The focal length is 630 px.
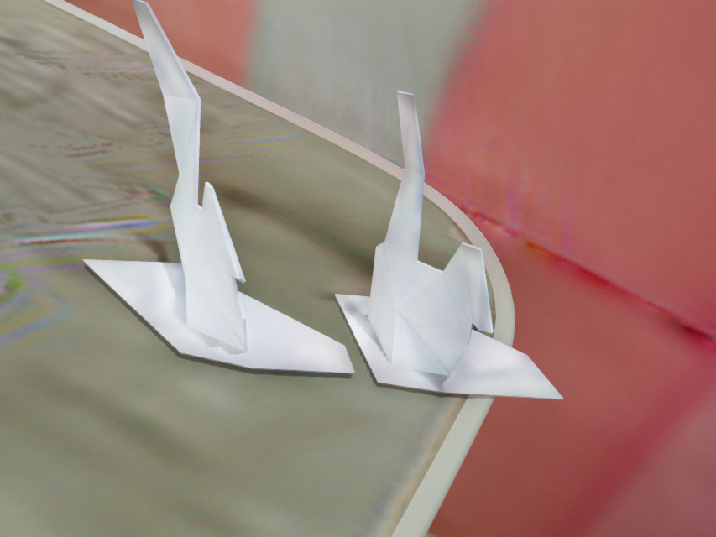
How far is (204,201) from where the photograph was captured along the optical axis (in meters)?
0.113

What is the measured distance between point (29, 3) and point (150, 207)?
11.3cm

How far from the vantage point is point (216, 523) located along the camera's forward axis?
0.104 meters

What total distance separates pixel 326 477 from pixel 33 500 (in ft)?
0.160

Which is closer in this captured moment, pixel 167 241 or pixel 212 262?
pixel 212 262

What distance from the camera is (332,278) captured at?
149 mm

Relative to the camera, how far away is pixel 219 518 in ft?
0.342

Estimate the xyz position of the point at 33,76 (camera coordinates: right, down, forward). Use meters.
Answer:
(-0.095, -0.056, 0.182)

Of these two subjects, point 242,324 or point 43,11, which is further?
point 43,11

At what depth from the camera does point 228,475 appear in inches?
4.32

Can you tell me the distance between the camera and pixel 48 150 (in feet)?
0.526

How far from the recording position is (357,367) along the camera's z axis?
13.2cm

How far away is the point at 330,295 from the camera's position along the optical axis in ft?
0.475

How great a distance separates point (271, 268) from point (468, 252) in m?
0.053

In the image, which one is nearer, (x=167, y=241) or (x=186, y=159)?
(x=186, y=159)

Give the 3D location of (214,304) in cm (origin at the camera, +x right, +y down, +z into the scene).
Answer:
(-2.9, 0.7, 12.6)

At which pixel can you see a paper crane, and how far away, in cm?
(233, 326), 12.4 cm
